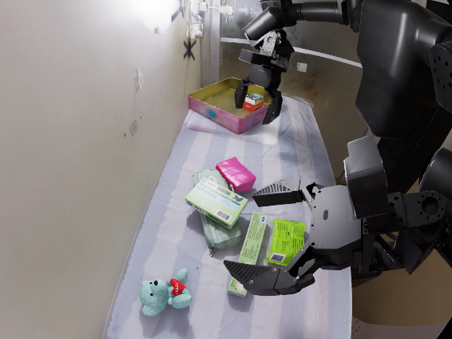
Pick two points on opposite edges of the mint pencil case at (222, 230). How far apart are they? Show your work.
Actual size ≈ 8.0 cm
Opposite edges: (204, 235), (240, 227)
Size in pixels = √((240 − 204)² + (235 − 227)²) = 37 px
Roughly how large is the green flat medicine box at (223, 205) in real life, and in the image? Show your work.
Actual size ≈ 12.5 cm
Opposite edges: (193, 188), (240, 215)
Size in pixels = √((240 − 193)² + (215 − 188)²) = 54 px
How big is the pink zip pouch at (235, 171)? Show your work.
Actual size ≈ 10.4 cm
Opposite edges: (226, 160), (249, 190)
Size in pixels = √((249 − 226)² + (190 − 160)²) = 38 px
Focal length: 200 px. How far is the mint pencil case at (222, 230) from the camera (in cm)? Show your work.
Distance from the camera = focal length × actual size ÷ size in pixels = 200 × 8.0 ÷ 37 = 43.2 cm
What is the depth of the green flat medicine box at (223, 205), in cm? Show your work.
Distance from the camera = focal length × actual size ÷ size in pixels = 200 × 12.5 ÷ 54 = 46.3 cm
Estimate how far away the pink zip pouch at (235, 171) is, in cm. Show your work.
Distance from the camera = focal length × actual size ÷ size in pixels = 200 × 10.4 ÷ 38 = 54.7 cm
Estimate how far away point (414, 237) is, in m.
0.102
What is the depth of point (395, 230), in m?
0.106
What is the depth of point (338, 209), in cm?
17.1
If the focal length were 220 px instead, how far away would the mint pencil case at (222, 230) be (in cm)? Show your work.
Distance from the camera = focal length × actual size ÷ size in pixels = 220 × 8.0 ÷ 37 = 47.6 cm
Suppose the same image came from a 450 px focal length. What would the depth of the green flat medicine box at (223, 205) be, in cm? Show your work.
Distance from the camera = focal length × actual size ÷ size in pixels = 450 × 12.5 ÷ 54 = 104.2 cm
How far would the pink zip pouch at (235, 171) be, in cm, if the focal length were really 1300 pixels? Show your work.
Distance from the camera = focal length × actual size ÷ size in pixels = 1300 × 10.4 ÷ 38 = 355.8 cm
